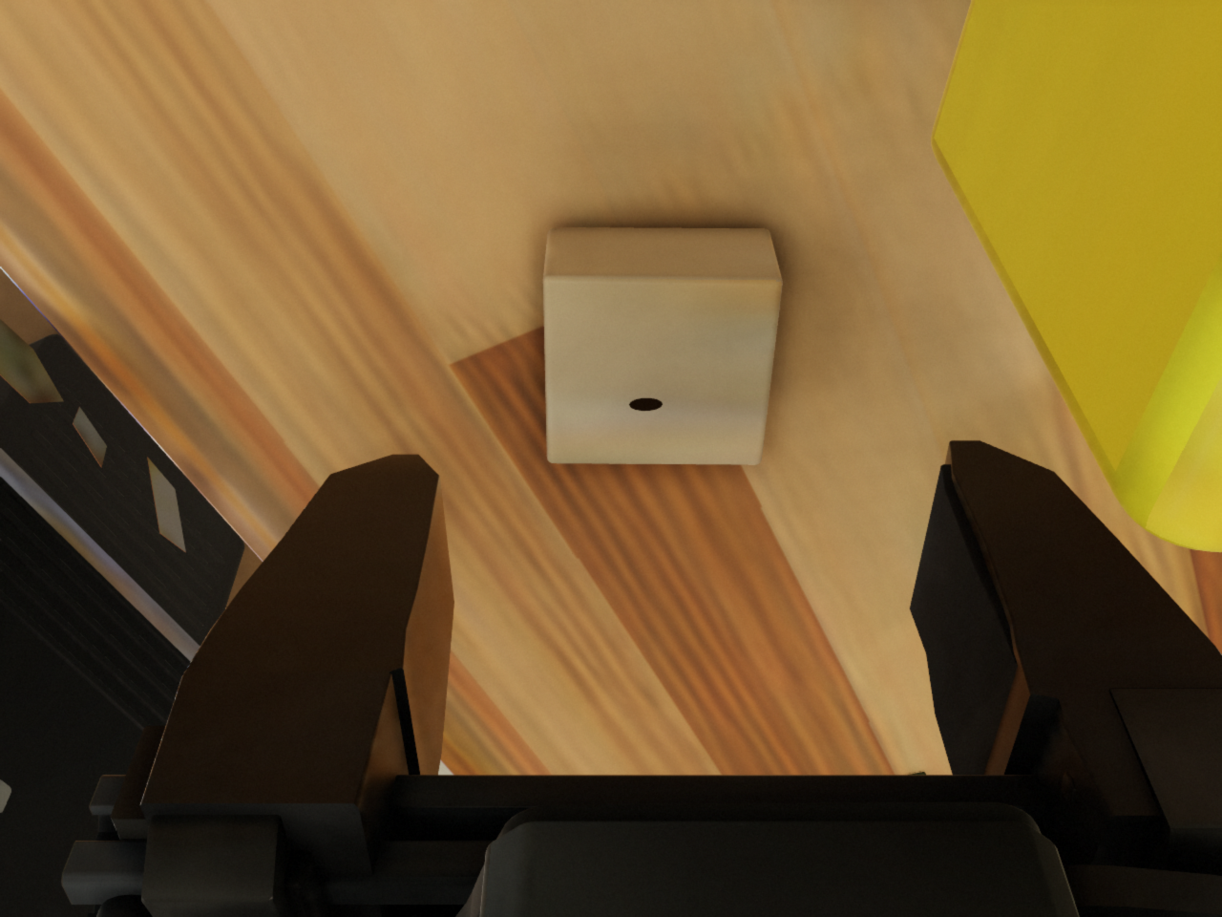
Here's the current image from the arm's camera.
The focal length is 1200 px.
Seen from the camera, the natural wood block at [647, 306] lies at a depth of 5.9 inches.
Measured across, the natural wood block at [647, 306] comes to 1.2 inches.
